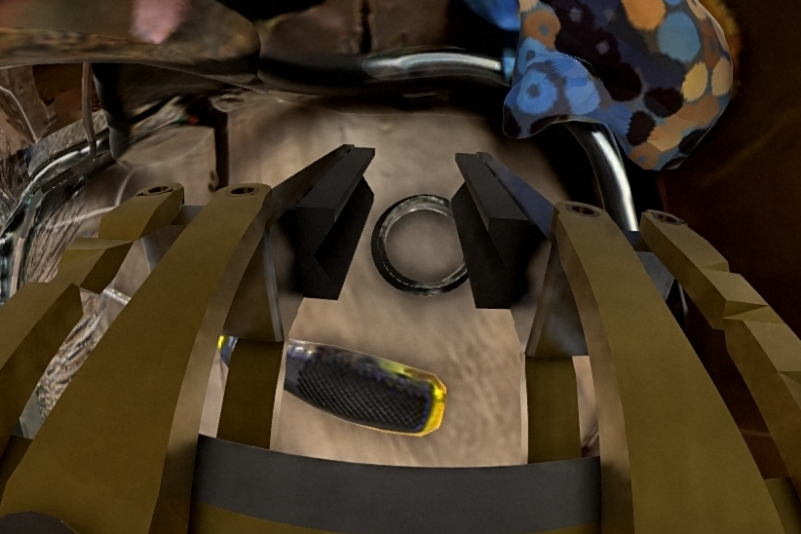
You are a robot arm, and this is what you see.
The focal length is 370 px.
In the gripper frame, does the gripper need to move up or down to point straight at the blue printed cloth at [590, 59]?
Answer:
In gripper coordinates, the vertical direction toward the blue printed cloth at [590, 59] is up.
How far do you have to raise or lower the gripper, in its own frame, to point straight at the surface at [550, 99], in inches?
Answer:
The up/down offset of the surface at [550, 99] from the tool axis, in the tool frame, is 1.2 in up.
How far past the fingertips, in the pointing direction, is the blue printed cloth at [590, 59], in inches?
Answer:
Projected onto the approach axis, the distance from the fingertips to the blue printed cloth at [590, 59] comes to 3.0 in.
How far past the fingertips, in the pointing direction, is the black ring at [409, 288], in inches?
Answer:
Projected onto the approach axis, the distance from the fingertips to the black ring at [409, 288] comes to 1.4 in.
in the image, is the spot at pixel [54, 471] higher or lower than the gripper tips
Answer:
In the image, the spot at pixel [54, 471] appears lower than the gripper tips.
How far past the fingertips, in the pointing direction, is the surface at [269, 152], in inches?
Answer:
Projected onto the approach axis, the distance from the fingertips to the surface at [269, 152] comes to 3.1 in.
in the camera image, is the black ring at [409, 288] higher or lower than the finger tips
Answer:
In the camera image, the black ring at [409, 288] appears lower than the finger tips.
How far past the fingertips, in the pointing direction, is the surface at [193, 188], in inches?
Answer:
Projected onto the approach axis, the distance from the fingertips to the surface at [193, 188] comes to 3.0 in.
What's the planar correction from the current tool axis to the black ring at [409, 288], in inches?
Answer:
The alignment correction needed for the black ring at [409, 288] in the gripper's own frame is 0.1 in to the left and 2.7 in down.
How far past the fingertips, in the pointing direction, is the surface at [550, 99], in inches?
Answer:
Projected onto the approach axis, the distance from the fingertips to the surface at [550, 99] comes to 2.0 in.
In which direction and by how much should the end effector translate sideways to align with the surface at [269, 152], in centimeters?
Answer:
To be in line with the surface at [269, 152], the fingertips should slide 8.8 cm to the left.
